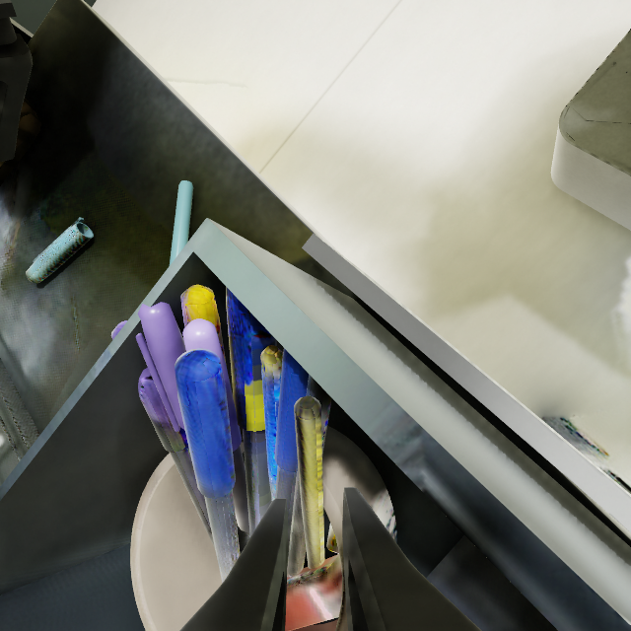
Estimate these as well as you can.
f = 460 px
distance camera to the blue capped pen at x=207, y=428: 10.1 centimeters
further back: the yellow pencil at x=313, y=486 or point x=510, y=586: point x=510, y=586
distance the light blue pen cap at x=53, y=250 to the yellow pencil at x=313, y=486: 23.0 centimeters
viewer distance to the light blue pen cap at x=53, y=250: 26.8 centimeters
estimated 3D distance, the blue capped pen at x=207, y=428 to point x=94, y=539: 11.9 centimeters
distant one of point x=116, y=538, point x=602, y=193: point x=602, y=193
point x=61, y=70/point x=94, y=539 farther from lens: point x=61, y=70
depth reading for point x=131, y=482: 16.7 centimeters
